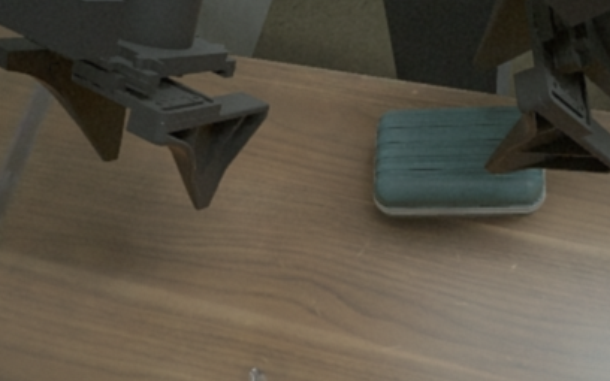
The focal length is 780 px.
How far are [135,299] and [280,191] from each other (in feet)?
0.467

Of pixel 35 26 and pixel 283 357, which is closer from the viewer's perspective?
pixel 35 26

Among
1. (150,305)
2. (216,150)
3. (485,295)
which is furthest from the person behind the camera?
(150,305)

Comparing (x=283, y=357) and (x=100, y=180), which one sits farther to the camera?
(x=100, y=180)

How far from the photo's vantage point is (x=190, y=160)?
420 millimetres

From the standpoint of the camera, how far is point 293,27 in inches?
68.46

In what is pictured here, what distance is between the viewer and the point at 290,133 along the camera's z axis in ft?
2.106

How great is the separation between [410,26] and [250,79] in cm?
38.2

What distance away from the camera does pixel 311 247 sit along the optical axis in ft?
1.969

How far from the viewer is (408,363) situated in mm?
552

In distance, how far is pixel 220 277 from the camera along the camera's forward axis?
0.606 metres

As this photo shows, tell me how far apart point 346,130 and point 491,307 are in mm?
182

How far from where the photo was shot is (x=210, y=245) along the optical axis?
618 millimetres

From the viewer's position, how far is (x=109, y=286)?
622 mm

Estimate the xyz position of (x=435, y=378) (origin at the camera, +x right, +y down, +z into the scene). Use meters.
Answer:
(0.092, 0.132, 0.544)

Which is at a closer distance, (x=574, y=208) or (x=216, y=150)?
(x=216, y=150)

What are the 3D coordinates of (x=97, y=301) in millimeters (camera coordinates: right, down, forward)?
(-165, 88, 620)

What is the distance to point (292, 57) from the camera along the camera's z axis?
1.710m

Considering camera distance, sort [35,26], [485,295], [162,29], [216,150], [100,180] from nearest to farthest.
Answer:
[35,26] → [162,29] → [216,150] → [485,295] → [100,180]

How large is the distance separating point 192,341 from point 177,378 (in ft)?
0.097

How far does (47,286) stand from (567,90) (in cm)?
43.9

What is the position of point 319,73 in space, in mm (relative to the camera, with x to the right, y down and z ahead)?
(12, -98, 658)

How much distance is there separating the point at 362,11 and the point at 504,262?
123.6 cm
